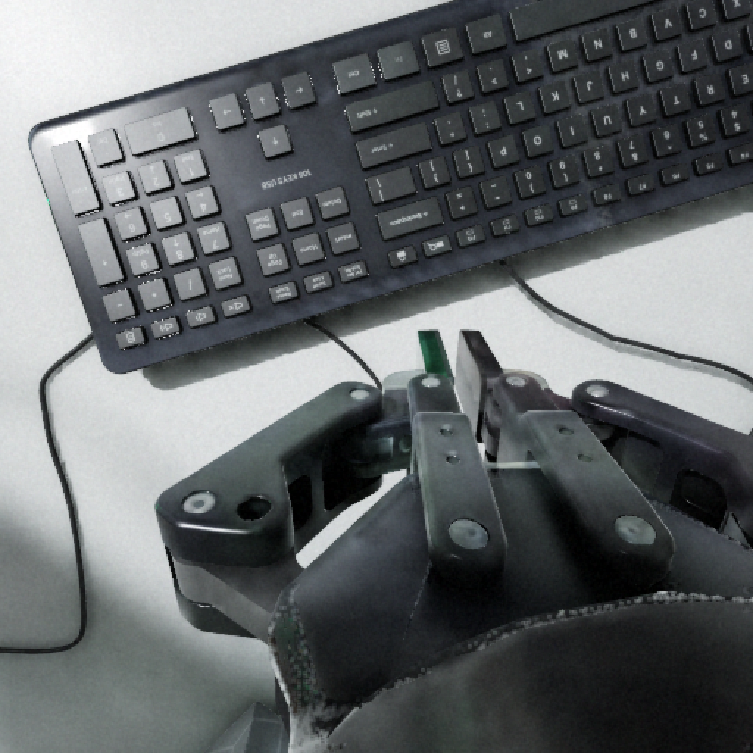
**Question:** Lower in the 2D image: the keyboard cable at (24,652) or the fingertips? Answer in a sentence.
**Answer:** In the 2D image, the keyboard cable at (24,652) appears lower than the fingertips.

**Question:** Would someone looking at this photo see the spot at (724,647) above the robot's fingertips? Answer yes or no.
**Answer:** No.

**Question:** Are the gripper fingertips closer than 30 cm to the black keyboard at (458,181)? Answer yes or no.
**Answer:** yes

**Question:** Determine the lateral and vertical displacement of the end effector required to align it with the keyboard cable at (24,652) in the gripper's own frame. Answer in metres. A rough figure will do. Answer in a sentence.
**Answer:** The in-plane displacement from the gripper axis to the keyboard cable at (24,652) amounts to 0.24 m to the left and 0.22 m down.

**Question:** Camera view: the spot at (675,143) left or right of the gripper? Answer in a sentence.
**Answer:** With the gripper as reference, the spot at (675,143) sits to the right.

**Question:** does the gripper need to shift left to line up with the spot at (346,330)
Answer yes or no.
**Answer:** yes

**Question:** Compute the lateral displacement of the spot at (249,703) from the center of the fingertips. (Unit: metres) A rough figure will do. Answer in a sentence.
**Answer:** The left/right displacement of the spot at (249,703) relative to the tool tip is 0.11 m to the left.

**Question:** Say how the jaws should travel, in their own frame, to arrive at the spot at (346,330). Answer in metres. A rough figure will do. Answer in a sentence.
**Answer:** The fingertips will meet the spot at (346,330) after a gripper-frame move of 0.04 m to the left, 0.04 m down and 0.12 m forward.

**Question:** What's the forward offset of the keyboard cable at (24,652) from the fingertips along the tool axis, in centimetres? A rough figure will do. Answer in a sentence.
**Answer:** Along where the gripper points, the separation between its tips and the keyboard cable at (24,652) is 5 cm.

